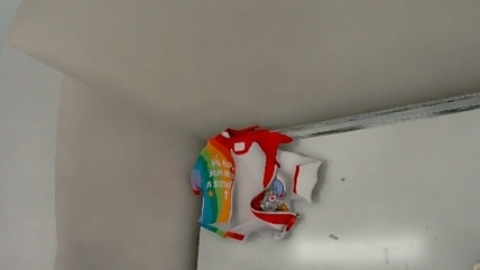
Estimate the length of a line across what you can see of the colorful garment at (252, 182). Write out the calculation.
Physical size ≈ 38.5 cm
Edge pixels: (234, 238), (270, 131)
Size in pixels = √((270 − 234)² + (238 − 131)²) = 113 px
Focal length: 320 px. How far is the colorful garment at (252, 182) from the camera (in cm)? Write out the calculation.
Distance from the camera = focal length × physical size ÷ size in pixels = 320 × 38.5 ÷ 113 = 109.0 cm
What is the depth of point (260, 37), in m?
0.665
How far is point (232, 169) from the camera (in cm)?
112.4
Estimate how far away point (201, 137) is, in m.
1.295
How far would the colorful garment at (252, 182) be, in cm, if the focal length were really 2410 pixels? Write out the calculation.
Distance from the camera = focal length × physical size ÷ size in pixels = 2410 × 38.5 ÷ 113 = 821.1 cm
